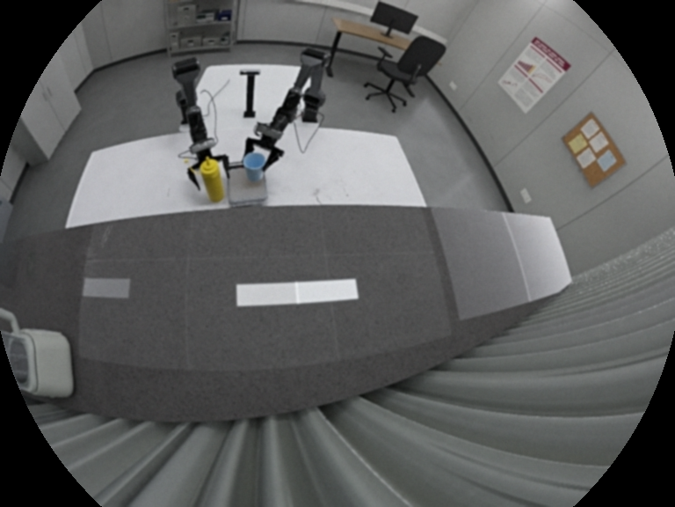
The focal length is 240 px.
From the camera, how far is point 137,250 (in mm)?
536

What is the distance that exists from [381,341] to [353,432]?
276mm

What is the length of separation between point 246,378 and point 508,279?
1.118m

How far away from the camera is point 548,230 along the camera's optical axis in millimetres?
1261

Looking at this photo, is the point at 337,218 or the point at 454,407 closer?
the point at 454,407

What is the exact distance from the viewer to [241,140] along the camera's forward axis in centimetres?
89.3

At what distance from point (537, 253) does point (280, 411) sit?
1529mm

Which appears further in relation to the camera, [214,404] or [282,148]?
[282,148]

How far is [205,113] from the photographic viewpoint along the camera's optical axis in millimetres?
901

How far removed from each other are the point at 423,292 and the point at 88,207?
136.5 cm

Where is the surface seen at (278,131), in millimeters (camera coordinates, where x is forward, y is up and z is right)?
(642, 368, -179)

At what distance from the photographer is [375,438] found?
37.3 cm

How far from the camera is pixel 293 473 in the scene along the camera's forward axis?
0.249 m

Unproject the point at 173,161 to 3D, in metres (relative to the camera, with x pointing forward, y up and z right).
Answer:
(0.769, 0.378, -0.675)

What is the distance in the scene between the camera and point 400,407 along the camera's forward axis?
532 mm

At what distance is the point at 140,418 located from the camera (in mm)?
372

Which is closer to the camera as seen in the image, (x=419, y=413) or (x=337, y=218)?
(x=419, y=413)

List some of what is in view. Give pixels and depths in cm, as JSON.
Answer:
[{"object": "yellow squeeze bottle", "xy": [217, 194], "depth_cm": 72.1}, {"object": "light blue cup", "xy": [253, 169], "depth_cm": 69.2}]
